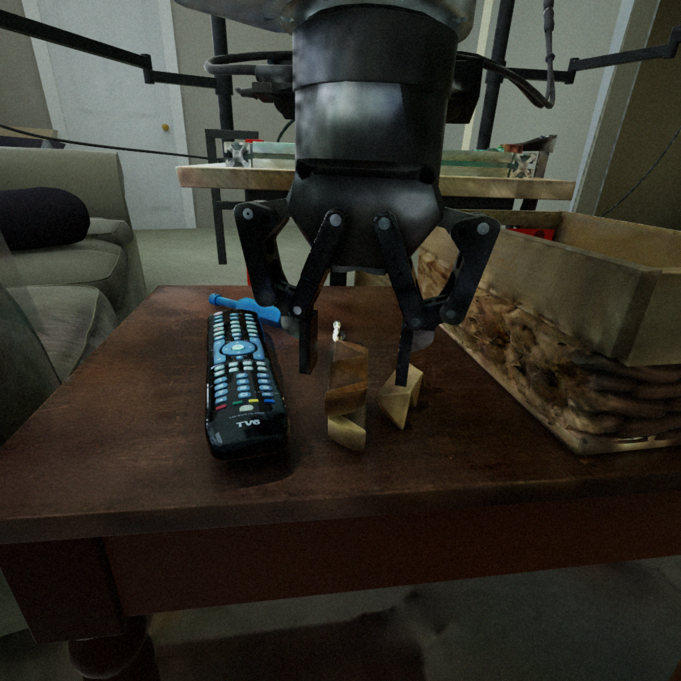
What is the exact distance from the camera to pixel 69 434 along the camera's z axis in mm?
246

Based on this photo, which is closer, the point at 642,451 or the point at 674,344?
the point at 674,344

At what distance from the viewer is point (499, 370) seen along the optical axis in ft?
1.070

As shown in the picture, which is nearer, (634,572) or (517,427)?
(517,427)

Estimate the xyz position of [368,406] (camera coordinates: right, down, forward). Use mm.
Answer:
(21, 49, 290)

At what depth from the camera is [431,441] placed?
0.839 feet

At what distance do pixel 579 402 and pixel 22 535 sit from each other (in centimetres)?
31.7

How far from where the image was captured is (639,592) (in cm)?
75.8

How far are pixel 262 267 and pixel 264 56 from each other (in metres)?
0.138

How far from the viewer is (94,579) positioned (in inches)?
8.81

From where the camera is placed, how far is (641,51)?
824 millimetres

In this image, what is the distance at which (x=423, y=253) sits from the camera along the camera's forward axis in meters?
0.458

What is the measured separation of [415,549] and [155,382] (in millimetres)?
229

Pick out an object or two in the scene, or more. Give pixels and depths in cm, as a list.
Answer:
- long remote (243,350): 29.9 cm

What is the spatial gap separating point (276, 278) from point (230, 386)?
7.6 cm

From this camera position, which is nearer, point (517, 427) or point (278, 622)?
point (517, 427)

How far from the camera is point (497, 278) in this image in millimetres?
314

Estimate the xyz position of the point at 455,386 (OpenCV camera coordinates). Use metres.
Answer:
(0.096, 0.038, 0.323)
